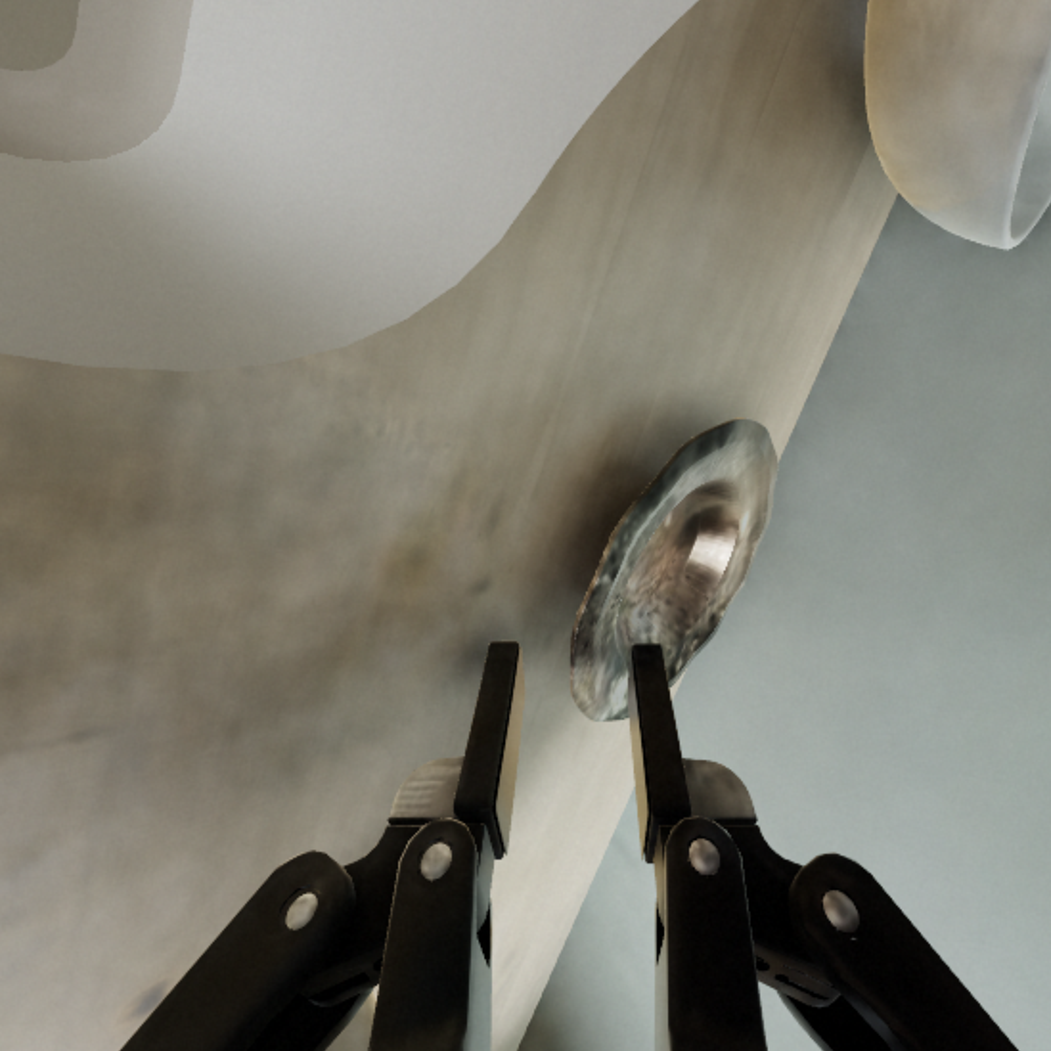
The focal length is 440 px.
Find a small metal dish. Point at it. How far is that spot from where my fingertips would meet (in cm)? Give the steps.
Where the fingertips would meet: at (576, 667), depth ≈ 11.4 cm
Small metal dish: at (642, 592), depth ≈ 15.9 cm
Forward = object depth − fingertip depth = 15.9 − 11.4 = 4.5 cm
Right of the fingertips ≈ 2.3 cm
Down from the fingertips ≈ -0.9 cm
Distance = √(forward² + right² + down²) = √(4.5² + 2.3² + (-0.9)²) = 5.1 cm
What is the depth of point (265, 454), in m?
0.063
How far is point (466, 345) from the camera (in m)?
0.078
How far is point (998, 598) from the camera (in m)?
0.164
